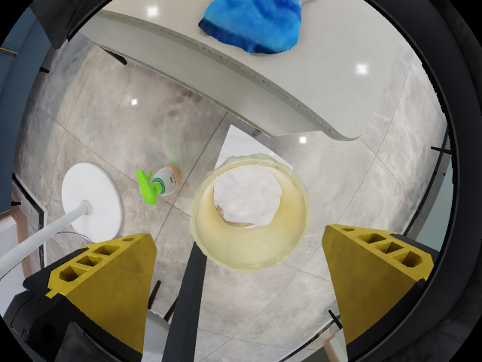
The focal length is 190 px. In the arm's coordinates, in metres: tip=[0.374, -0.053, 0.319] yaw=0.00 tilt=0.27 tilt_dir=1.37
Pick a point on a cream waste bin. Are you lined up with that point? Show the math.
Cream waste bin: pixel (209, 231)
Spot straight below the gripper: (229, 169)
Gap right in the picture ≈ -0.058 m
Gap up in the picture ≈ -0.155 m
Picture right, in the arm's axes = (cos(yaw), sin(yaw)) = (cos(0.00), sin(0.00)) = (1.000, 0.000)
Picture up, in the arm's axes = (-sin(yaw), cos(yaw)) = (0.000, 1.000)
Move = gap right × picture right + gap up × picture up = -0.058 × (1.000, 0.000) + (-0.155) × (0.000, 1.000) = (-0.058, -0.155) m
New position = tip + move = (0.374, -0.053) + (-0.058, -0.155) = (0.316, -0.208) m
Distance to move = √((-0.058)² + (-0.155)²) = 0.165 m
Lined up (within 0.02 m)? 0.165 ≥ 0.02, so no
